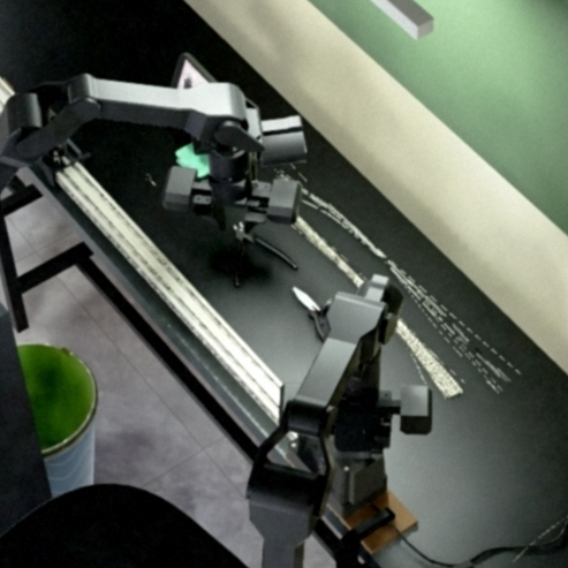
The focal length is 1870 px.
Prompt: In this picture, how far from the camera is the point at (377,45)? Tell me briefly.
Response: About 2.64 m.

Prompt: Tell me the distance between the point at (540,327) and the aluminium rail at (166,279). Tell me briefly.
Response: Just about 0.54 m.

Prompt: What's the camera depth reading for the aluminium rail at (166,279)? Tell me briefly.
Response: The camera is 2.64 m from the aluminium rail at (166,279).

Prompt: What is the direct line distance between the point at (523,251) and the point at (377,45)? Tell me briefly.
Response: ~0.36 m

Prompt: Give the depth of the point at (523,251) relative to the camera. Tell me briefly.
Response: 2.58 m or so.

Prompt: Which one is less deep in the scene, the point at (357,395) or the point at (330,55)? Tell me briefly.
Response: The point at (357,395) is nearer.

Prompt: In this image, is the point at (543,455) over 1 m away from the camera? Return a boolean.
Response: true

